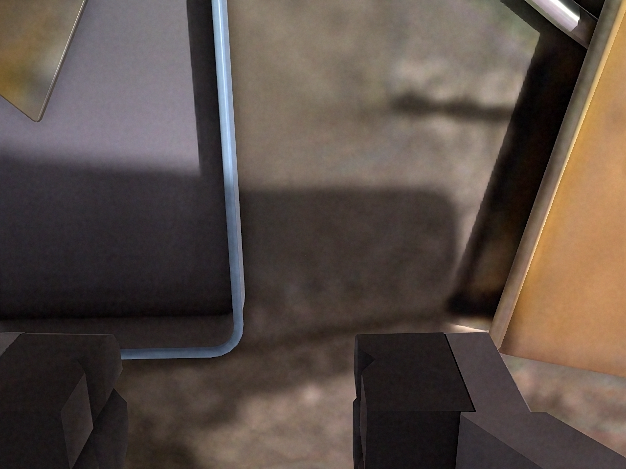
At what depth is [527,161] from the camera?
0.147m

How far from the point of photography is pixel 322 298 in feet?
0.518

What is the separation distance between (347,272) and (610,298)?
0.057 meters

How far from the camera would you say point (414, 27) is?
137 millimetres

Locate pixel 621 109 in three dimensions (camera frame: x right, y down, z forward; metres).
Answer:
(0.059, -0.024, 0.124)

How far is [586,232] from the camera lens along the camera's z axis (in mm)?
132

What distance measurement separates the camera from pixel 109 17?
0.434ft

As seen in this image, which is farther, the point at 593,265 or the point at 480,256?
the point at 480,256

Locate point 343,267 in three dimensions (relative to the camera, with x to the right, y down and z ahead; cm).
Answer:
(0.7, 0.8, 15.5)

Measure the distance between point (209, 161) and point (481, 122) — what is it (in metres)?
0.060

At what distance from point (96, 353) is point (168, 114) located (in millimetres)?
81

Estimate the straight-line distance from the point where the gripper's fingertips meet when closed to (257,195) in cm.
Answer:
7.6

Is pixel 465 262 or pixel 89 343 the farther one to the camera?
pixel 465 262

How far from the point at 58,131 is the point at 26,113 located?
2.9 centimetres

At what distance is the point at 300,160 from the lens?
14.6 cm

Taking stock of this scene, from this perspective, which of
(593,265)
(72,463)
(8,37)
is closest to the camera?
(72,463)

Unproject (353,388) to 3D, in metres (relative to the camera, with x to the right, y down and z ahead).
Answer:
(0.010, 0.039, 0.166)

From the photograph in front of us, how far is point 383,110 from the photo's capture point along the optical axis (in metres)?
0.143

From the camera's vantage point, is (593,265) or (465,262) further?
(465,262)

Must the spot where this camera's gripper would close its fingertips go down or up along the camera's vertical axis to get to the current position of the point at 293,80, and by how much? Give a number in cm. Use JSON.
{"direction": "up", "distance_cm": 5.0}

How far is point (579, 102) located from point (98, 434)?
0.343 feet

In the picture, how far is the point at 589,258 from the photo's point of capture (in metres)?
0.134

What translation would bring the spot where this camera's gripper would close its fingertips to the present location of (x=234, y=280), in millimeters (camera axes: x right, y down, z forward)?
(-7, -8, 56)

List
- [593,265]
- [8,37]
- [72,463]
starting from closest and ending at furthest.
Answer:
[72,463] → [8,37] → [593,265]

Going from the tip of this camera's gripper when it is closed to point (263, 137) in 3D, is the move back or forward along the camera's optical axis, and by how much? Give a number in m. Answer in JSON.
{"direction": "forward", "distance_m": 0.066}

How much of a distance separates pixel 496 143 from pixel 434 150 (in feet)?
0.046

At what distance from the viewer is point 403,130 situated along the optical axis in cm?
14.4
